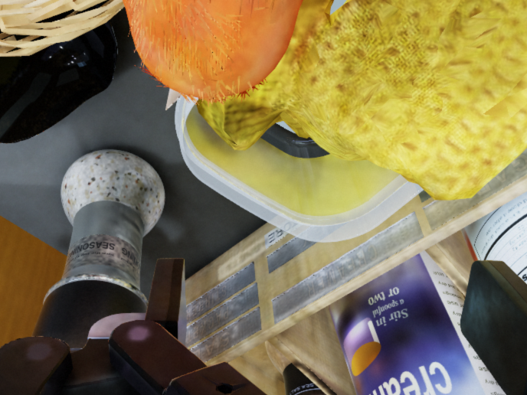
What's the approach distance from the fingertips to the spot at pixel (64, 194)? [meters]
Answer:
The axial distance from the jaws to the spot at pixel (64, 194) is 0.172 meters.
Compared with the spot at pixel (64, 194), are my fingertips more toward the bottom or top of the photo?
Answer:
The fingertips are nearer the bottom of the photo than the spot at pixel (64, 194).
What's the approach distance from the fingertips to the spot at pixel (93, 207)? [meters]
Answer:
The axial distance from the jaws to the spot at pixel (93, 207) is 0.151 meters.
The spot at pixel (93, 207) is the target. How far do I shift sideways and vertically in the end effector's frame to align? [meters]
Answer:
In gripper coordinates, pointing the fingers straight at the spot at pixel (93, 207) calls for a shift of 0.092 meters left and 0.032 meters down.
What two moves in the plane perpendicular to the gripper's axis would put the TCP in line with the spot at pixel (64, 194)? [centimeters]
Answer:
The sideways and vertical offset from the gripper's axis to the spot at pixel (64, 194) is 11.2 centimeters left and 3.3 centimeters down.
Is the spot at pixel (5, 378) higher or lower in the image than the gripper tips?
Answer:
The spot at pixel (5, 378) is lower in the image.
